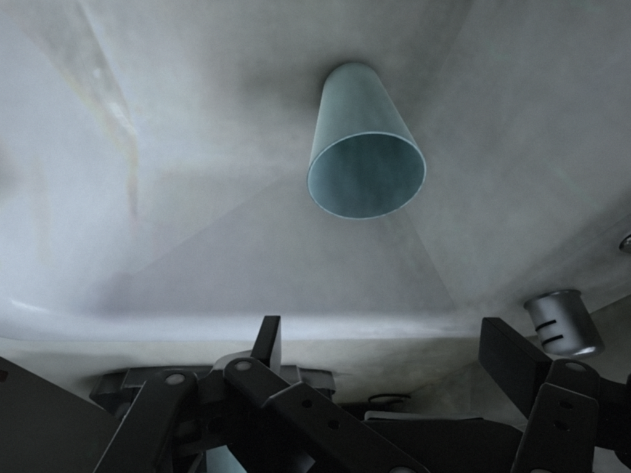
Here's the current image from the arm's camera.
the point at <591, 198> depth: 22 cm
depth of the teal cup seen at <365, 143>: 34 cm
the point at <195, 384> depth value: 10 cm
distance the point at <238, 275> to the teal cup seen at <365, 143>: 18 cm
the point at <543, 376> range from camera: 11 cm
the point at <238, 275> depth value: 33 cm
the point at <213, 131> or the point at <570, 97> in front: the point at <570, 97>
